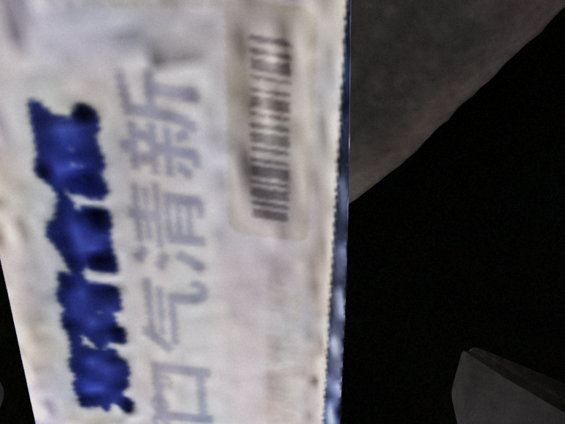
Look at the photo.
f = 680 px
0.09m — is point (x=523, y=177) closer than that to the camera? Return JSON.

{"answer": false}

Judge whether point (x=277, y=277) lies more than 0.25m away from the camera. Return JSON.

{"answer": false}

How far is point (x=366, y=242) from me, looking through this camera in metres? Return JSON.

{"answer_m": 0.258}

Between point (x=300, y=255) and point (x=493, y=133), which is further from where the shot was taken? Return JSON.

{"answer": "point (x=493, y=133)"}

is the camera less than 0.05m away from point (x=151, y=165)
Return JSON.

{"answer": false}

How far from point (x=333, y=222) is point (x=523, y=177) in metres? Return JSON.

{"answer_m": 0.146}

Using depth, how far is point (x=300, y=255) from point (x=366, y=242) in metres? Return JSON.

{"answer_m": 0.151}

